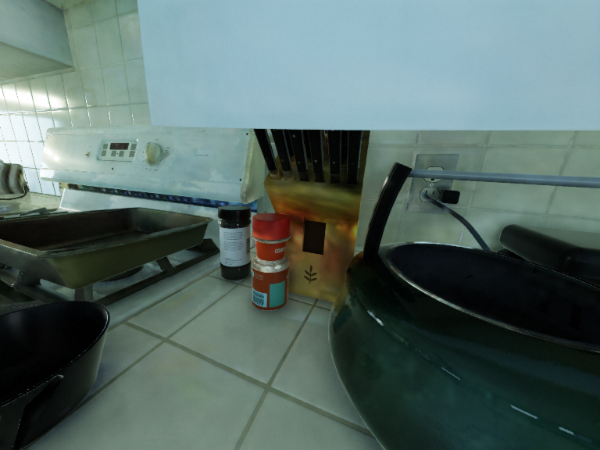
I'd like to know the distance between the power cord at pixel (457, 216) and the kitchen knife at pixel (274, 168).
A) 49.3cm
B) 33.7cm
B
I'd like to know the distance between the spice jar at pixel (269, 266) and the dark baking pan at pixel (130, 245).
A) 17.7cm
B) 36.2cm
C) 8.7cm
A
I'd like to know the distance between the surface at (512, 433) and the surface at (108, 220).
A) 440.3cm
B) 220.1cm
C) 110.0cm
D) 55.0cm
D
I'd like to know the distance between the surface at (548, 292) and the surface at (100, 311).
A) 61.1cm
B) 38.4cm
B
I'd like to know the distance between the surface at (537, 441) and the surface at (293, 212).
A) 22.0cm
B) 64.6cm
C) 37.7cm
A
